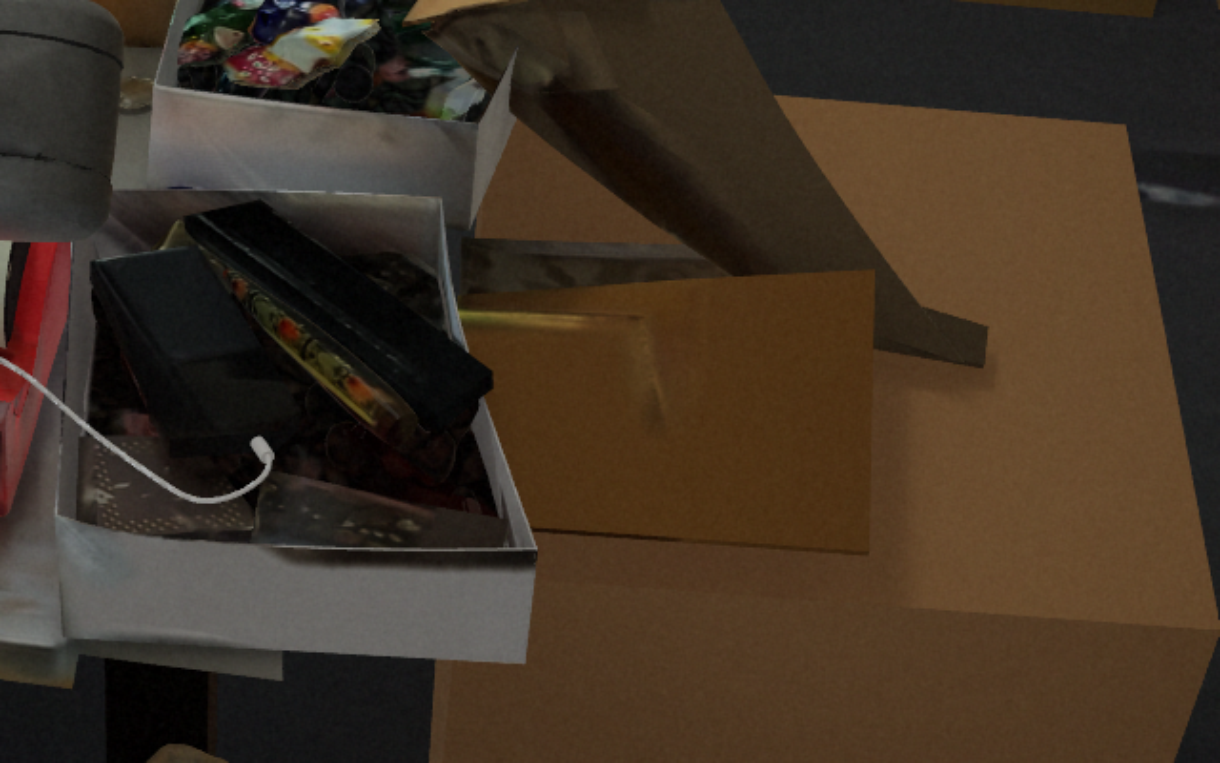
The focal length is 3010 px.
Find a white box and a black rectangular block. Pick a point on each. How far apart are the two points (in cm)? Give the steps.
White box: at (304, 586), depth ≈ 168.1 cm
Black rectangular block: at (201, 329), depth ≈ 176.3 cm
Difference in the image plane ≈ 16.1 cm
Depth difference = 176.3 - 168.1 = 8.2 cm
Total distance = √(difference in the image plane² + depth difference²) = √(16.1² + 8.2²) = 18.1 cm
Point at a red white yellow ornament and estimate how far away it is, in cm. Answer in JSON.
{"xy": [313, 46], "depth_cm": 196.5}
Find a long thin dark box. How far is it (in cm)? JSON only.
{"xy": [389, 420], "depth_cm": 171.1}
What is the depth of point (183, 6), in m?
2.05
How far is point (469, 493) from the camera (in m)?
1.74
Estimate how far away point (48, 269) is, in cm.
183.1
